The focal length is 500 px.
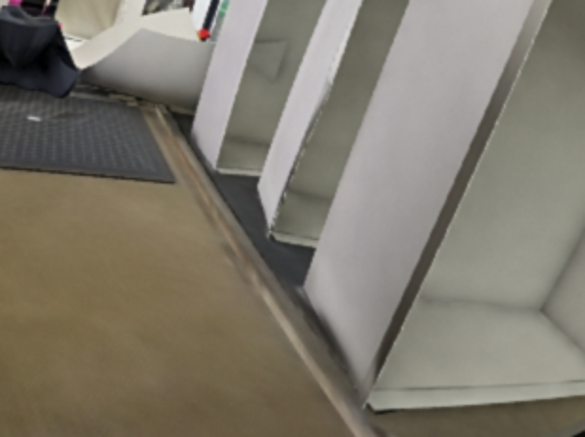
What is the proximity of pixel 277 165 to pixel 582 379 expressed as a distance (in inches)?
12.64

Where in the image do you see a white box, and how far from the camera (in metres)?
[574, 188], 0.379 metres

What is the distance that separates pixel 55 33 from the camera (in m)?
0.570

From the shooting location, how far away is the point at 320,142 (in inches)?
19.96

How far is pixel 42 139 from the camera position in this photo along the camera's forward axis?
466 millimetres

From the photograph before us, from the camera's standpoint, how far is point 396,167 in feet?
0.860

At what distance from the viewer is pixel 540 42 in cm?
30.6

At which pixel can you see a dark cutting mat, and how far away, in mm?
[127, 148], 511 mm

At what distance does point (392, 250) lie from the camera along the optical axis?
0.254 metres

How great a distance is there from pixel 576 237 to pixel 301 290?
258mm

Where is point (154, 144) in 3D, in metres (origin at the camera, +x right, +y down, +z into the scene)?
(-0.155, -0.082, 0.546)

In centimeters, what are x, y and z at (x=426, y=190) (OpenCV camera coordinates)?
(6.4, -1.4, 23.3)

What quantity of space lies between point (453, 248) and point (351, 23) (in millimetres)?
188

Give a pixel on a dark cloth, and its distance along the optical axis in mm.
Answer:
(50, 63), 590 mm

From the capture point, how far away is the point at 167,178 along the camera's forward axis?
1.538 ft

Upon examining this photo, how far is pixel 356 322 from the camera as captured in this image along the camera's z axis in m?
0.279

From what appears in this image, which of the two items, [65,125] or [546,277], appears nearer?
[546,277]

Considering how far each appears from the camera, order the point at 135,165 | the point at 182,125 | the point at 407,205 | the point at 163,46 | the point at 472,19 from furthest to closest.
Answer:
the point at 182,125
the point at 163,46
the point at 135,165
the point at 407,205
the point at 472,19

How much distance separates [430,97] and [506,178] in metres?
0.150

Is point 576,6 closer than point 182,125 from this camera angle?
Yes
